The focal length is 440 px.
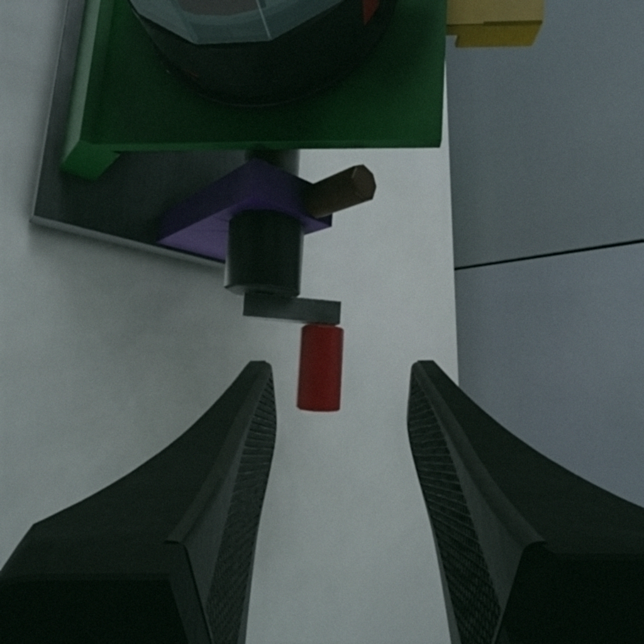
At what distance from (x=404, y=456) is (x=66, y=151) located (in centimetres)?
29.4

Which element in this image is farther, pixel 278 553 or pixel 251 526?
pixel 278 553

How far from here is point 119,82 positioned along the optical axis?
0.163 m

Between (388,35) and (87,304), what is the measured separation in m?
0.166

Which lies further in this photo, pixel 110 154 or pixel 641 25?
pixel 641 25

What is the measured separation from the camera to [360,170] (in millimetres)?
145

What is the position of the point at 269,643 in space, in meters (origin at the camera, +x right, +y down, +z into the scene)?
(-0.031, 0.187, 0.257)

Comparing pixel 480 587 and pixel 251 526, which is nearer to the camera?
pixel 480 587

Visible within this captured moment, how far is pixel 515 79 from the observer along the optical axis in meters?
0.474

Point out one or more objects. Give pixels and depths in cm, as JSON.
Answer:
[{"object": "stand", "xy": [159, 194], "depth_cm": 21.2}]

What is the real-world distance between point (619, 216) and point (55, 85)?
43.9 centimetres

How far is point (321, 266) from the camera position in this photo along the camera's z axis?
0.298m

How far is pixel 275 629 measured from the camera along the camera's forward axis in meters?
0.260

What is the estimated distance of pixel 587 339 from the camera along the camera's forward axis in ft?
1.378

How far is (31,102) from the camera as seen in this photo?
7.51 inches

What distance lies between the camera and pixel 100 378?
0.204 m

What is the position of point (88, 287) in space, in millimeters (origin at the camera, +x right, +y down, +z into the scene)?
(-107, -16, 202)

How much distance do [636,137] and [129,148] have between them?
43.1 cm
